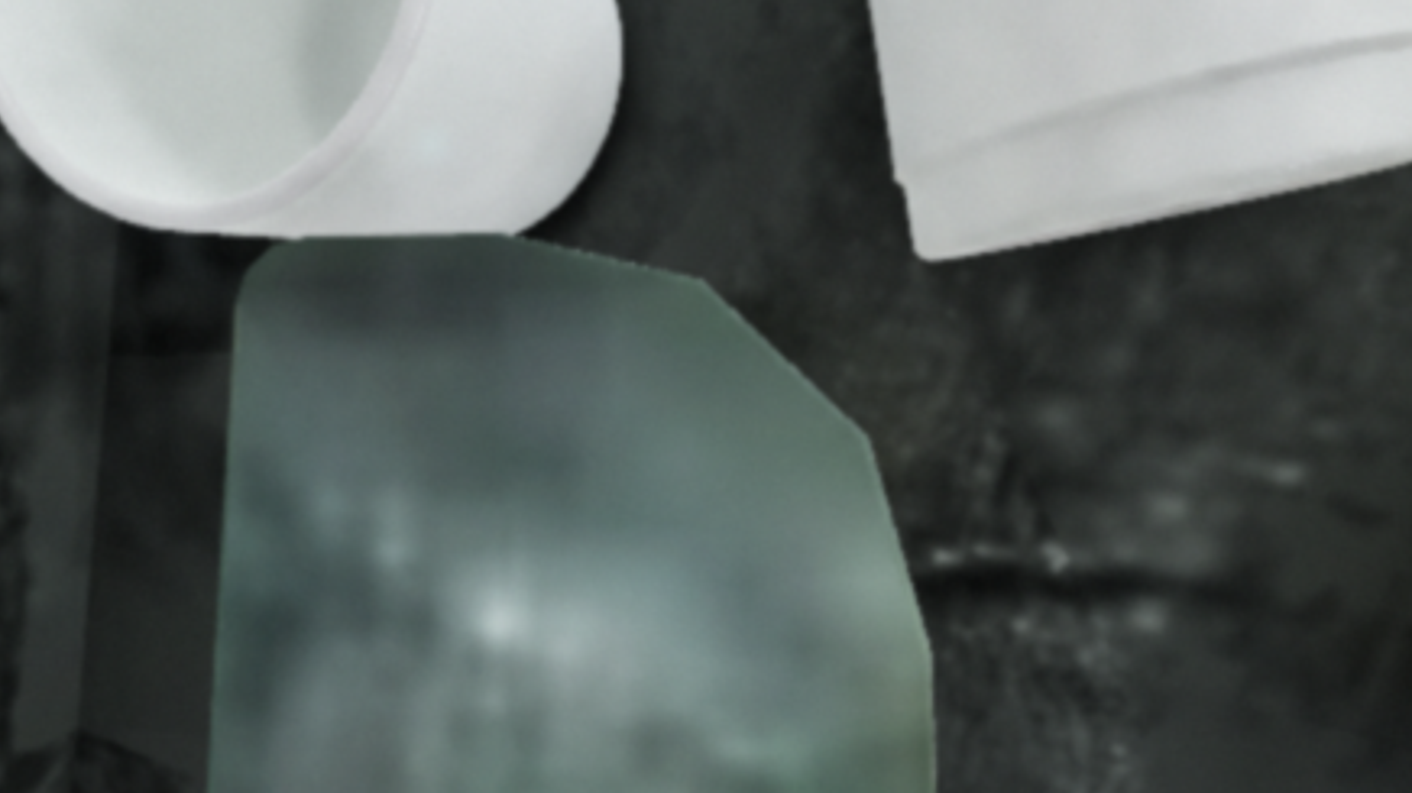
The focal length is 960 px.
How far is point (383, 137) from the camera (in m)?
0.125
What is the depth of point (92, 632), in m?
0.267
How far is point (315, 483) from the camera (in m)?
0.091
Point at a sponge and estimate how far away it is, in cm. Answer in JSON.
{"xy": [704, 674], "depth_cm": 8.6}
